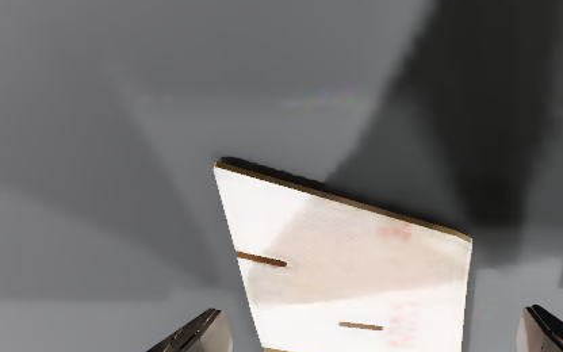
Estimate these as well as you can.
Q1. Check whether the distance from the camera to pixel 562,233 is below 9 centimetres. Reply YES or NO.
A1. NO

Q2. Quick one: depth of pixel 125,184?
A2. 13.9 centimetres

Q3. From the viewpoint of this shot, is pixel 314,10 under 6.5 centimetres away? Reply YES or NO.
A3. NO

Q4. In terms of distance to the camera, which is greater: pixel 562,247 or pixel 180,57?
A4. pixel 562,247

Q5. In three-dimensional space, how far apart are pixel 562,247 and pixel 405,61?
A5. 5.3 centimetres

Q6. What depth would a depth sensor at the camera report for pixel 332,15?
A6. 11.1 centimetres

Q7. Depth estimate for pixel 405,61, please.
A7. 11.6 centimetres

